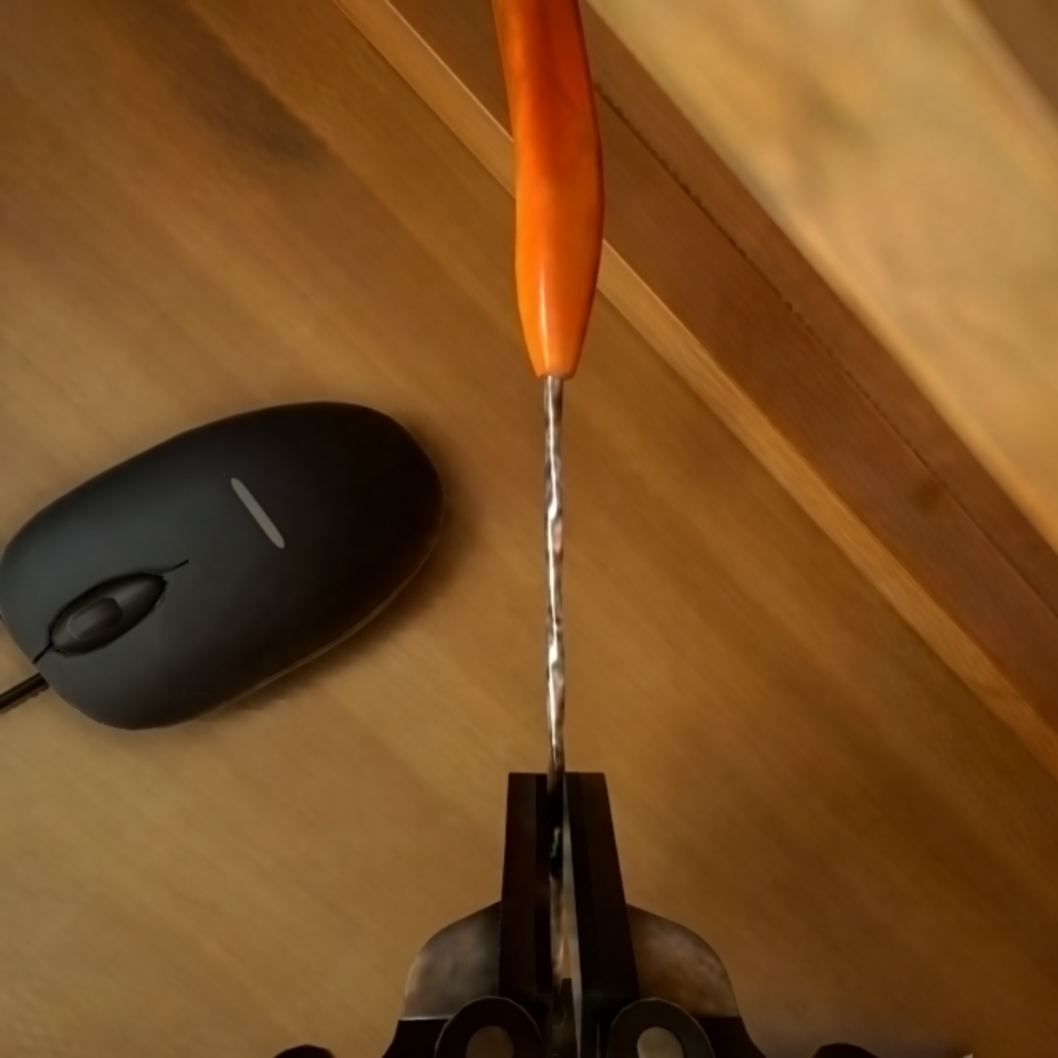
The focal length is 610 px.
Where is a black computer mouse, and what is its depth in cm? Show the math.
Location: (219, 557)
Opposite edges: (162, 441), (288, 672)
Apparent size = √((288 − 162)² + (672 − 441)²) = 263 px
Real size ≈ 6.1 cm
Depth = focal length × real size ÷ apparent size = 610 × 6.1 ÷ 263 = 14.1 cm
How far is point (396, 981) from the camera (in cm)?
16.3
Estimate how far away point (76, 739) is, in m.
0.147
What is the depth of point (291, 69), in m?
0.191
